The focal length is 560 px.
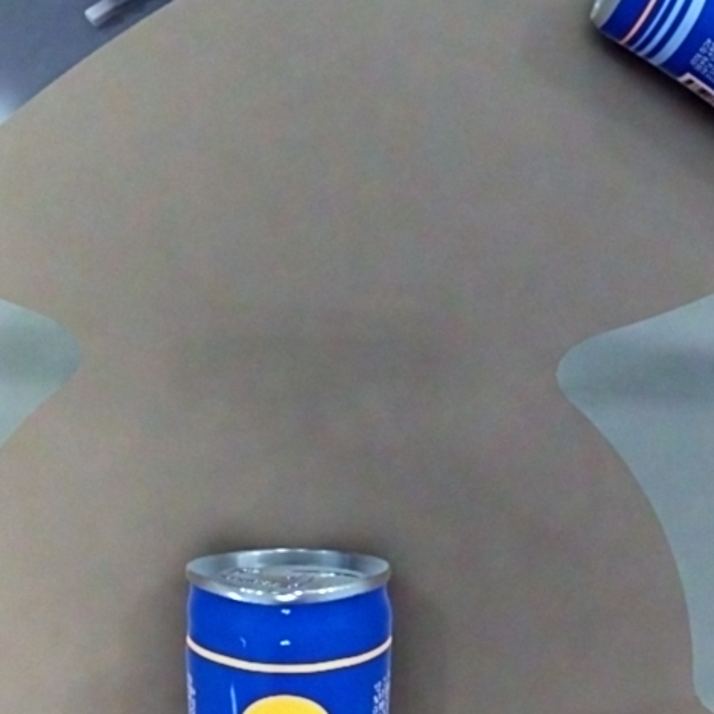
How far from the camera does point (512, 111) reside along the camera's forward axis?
19.6 centimetres

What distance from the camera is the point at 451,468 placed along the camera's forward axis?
0.557ft

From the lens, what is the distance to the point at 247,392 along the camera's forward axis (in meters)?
0.168

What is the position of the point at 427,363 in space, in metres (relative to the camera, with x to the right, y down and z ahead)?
(0.022, 0.002, 0.175)

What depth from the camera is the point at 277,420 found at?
0.549 ft

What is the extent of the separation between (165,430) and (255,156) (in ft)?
0.318

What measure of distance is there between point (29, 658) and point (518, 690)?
0.542 feet

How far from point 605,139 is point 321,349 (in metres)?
0.142

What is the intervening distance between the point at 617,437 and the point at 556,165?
20.3cm

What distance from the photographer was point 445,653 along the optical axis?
15.9 centimetres

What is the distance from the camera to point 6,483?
6.11 inches

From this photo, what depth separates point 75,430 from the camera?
16.1 cm

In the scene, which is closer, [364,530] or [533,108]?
[364,530]

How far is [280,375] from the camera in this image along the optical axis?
6.69 inches

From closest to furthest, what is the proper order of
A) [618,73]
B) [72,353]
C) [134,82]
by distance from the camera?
[72,353], [134,82], [618,73]

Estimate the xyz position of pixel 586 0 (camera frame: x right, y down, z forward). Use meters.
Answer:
(0.111, -0.169, 0.214)

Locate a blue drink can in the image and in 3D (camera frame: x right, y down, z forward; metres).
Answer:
(251, 673), at (-0.022, 0.068, 0.105)

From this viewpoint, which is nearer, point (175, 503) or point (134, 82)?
point (175, 503)
